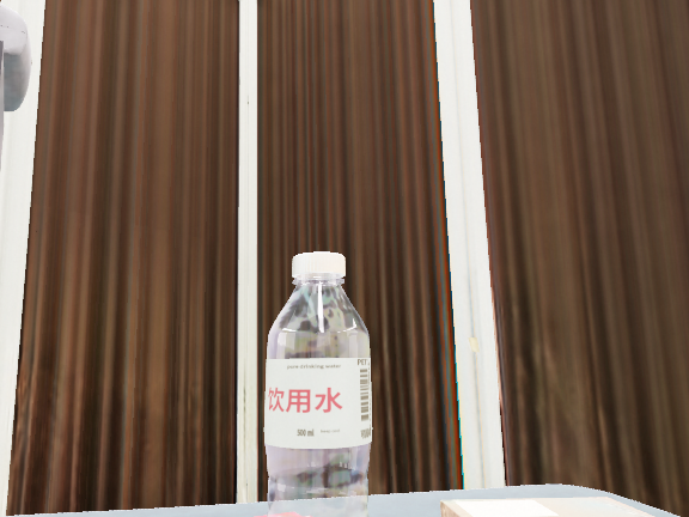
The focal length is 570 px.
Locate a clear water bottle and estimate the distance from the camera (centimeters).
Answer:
[334, 391], 29.4 centimeters

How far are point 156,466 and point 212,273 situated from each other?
38.3 centimetres

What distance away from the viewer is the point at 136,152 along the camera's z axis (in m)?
1.04

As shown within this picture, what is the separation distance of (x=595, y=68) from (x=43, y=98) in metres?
0.90

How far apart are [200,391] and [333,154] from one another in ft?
1.74

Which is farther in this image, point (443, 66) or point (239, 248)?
point (239, 248)

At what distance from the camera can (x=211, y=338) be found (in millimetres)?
1133

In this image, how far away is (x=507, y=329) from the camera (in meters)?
0.86

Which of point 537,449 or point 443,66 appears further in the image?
point 443,66

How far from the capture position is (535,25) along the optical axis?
949mm

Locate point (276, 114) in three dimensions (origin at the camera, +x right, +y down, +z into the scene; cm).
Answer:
(-14.9, -31.7, 123.5)

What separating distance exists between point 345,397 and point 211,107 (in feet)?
3.41

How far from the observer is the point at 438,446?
875 mm

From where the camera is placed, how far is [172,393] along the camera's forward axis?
1041mm

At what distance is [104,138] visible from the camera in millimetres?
986

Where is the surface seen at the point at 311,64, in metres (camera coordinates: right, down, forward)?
(-0.070, -0.405, 1.175)

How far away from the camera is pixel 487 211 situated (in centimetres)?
88.6

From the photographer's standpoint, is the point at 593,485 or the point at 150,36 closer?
the point at 593,485
